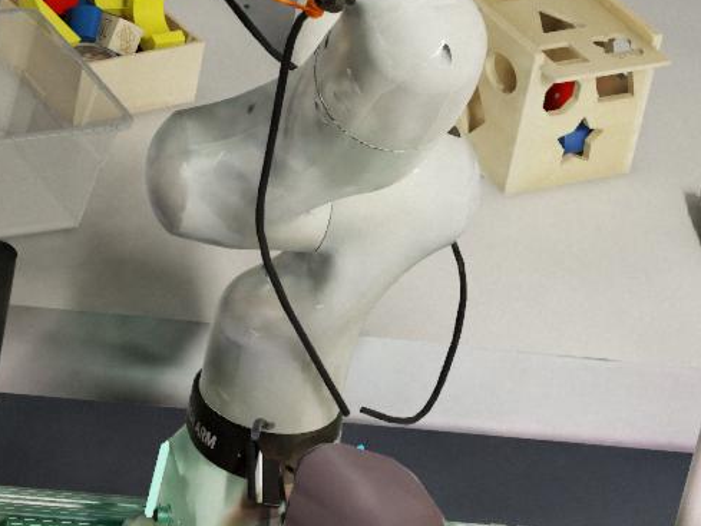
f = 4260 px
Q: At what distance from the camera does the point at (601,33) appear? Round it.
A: Around 376 centimetres.
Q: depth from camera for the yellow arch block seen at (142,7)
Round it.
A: Around 377 centimetres.
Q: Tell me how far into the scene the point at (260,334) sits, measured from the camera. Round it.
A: Around 320 centimetres.
